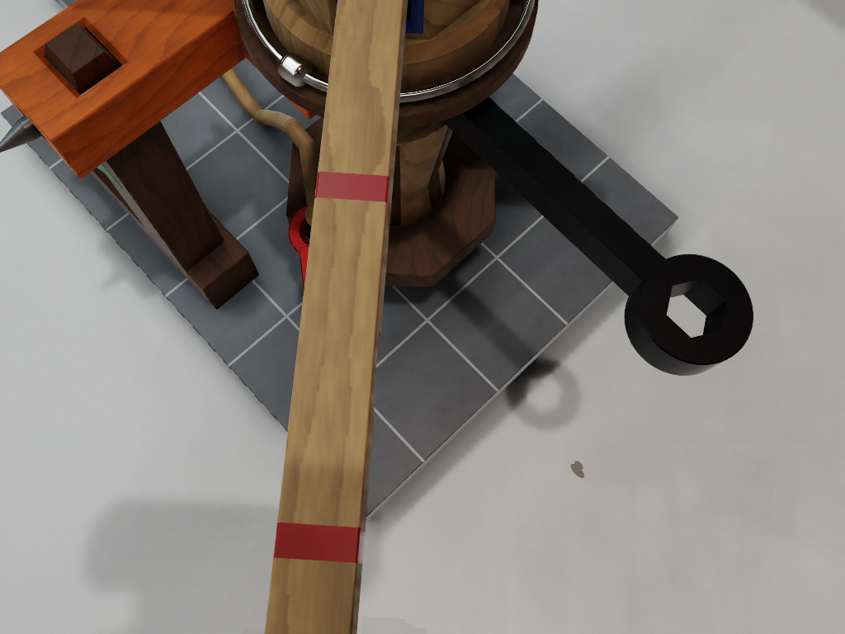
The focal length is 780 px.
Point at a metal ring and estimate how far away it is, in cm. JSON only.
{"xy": [468, 78], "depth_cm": 14.8}
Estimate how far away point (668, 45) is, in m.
0.301
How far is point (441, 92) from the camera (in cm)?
14.7
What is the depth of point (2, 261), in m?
0.267
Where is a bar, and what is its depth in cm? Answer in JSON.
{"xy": [319, 477], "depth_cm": 9.4}
